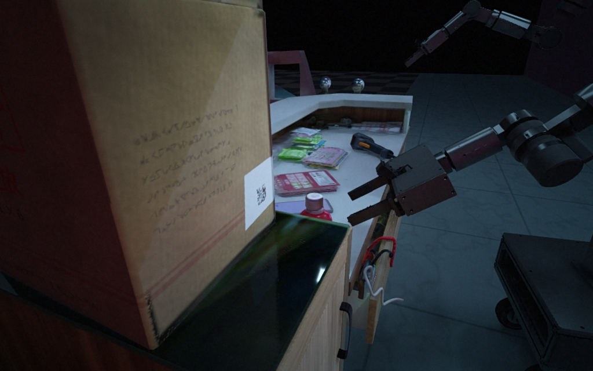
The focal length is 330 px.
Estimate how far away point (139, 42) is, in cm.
25.1
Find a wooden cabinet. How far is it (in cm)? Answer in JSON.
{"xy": [315, 358], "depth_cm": 43.3}
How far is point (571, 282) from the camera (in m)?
1.079
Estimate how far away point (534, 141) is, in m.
0.481
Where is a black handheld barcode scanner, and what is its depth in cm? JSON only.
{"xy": [365, 141], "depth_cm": 132.2}
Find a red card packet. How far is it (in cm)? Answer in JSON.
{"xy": [313, 177], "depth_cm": 105.3}
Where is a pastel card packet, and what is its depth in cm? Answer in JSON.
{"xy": [325, 152], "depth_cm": 125.9}
